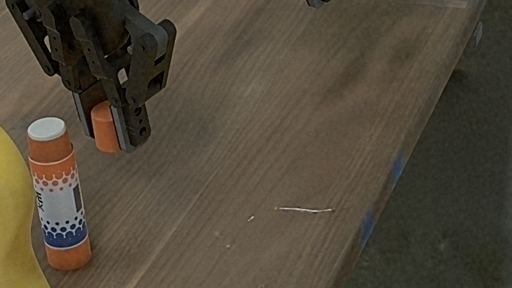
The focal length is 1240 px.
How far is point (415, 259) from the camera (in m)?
1.456
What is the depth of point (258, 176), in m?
0.829
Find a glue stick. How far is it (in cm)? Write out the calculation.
Pixel: (59, 242)
Edge pixels: (35, 197), (80, 189)
Apparent size = √((80 − 35)² + (197 − 189)²) = 46 px
Actual size ≈ 2.7 cm
Distance = focal length × actual size ÷ apparent size = 1240 × 2.7 ÷ 46 = 72.8 cm
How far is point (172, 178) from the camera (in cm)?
84.0
